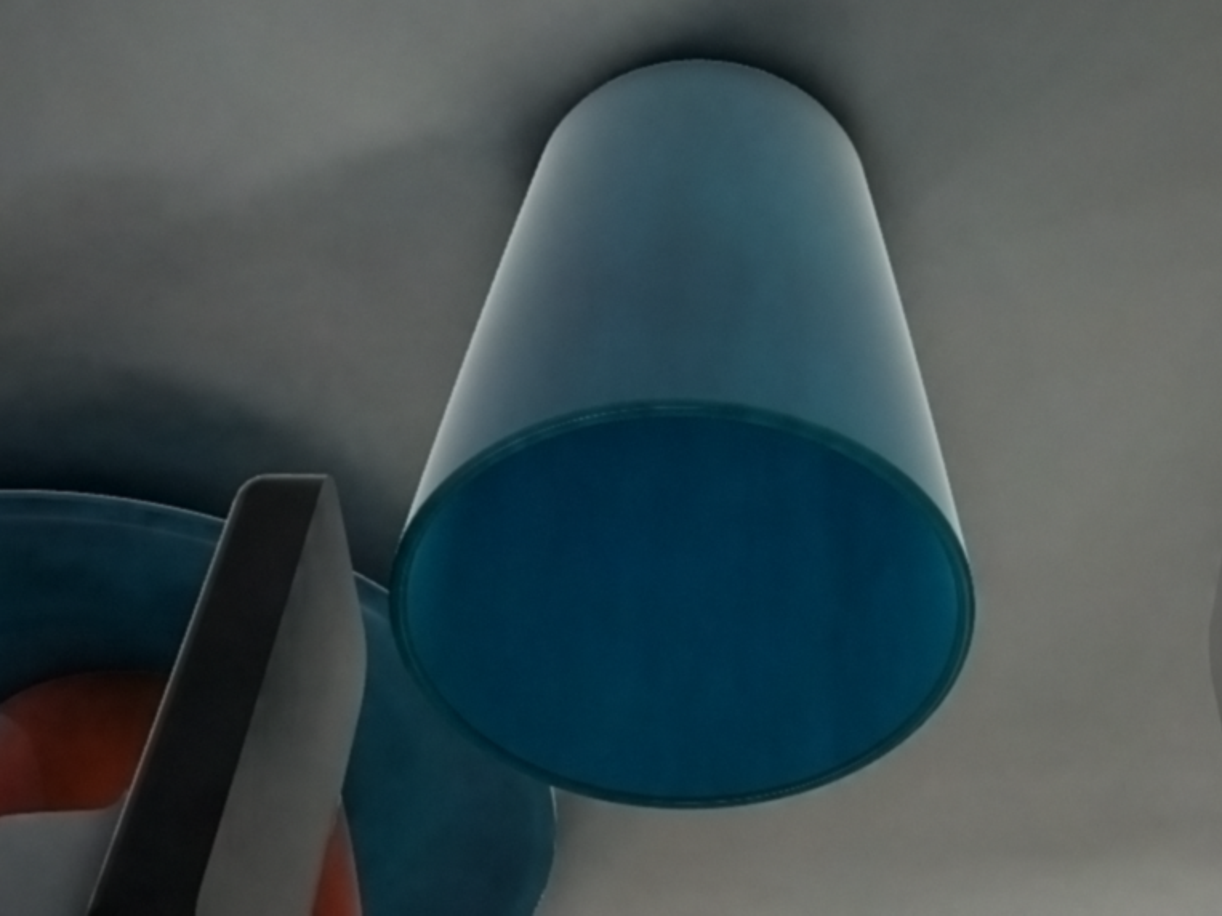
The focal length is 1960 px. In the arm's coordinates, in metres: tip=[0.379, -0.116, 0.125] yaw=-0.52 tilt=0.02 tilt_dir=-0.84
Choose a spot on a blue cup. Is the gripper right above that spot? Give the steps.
Blue cup: at (601, 470)
Going straight down, the gripper lands at: (786, 214)
Offset right in the image: about -0.016 m
Offset up in the image: about -0.014 m
Image right, in the arm's axes = (cos(yaw), sin(yaw)) = (cos(-0.52), sin(-0.52)) = (0.868, -0.497)
Image up, in the arm's axes = (-sin(yaw), cos(yaw)) = (0.497, 0.868)
Move = offset right * image right + offset up * image up = -0.016 * (0.868, -0.497) + (-0.014) * (0.497, 0.868) = (-0.021, -0.004) m
Goal = tip + move = (0.379, -0.116) + (-0.021, -0.004) = (0.358, -0.120) m
Distance to move = sqrt((-0.021)^2 + (-0.004)^2) = 0.021 m
Lined up (within 0.02 m)? 0.021 >= 0.02, so no
